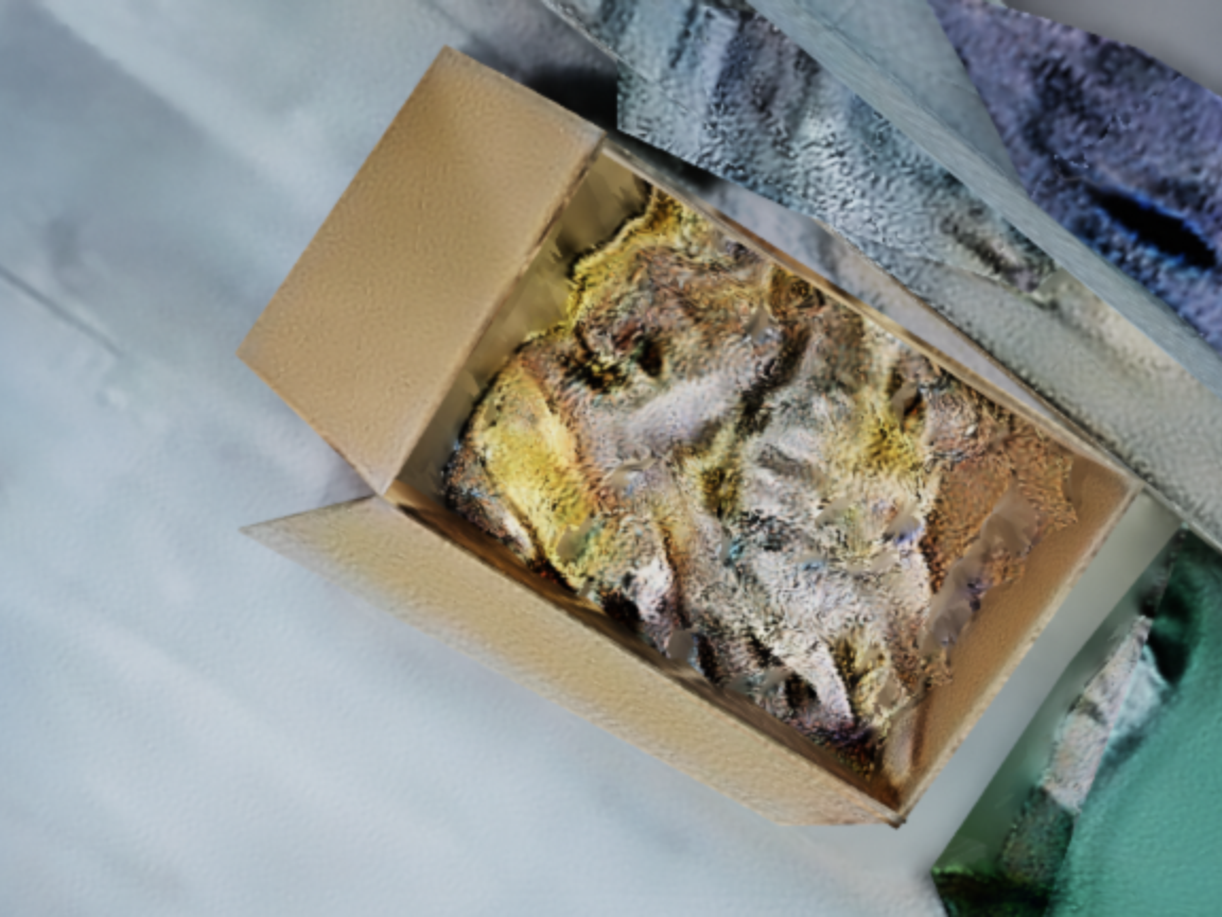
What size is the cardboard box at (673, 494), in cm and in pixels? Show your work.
Real size ~ 54.0 cm
Edge pixels: (301, 253), (991, 700)
Size in pixels = sqrt((991 - 301)**2 + (700 - 253)**2) = 822 px
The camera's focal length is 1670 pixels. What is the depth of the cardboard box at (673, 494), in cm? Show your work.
Depth = focal length * real size / size in pixels = 1670 * 54.0 / 822 = 109.7 cm
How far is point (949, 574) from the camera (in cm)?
110.8
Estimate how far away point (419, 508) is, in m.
1.035
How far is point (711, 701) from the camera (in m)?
1.069
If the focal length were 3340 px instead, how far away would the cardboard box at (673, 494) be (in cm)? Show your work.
Depth = focal length * real size / size in pixels = 3340 * 54.0 / 822 = 219.4 cm
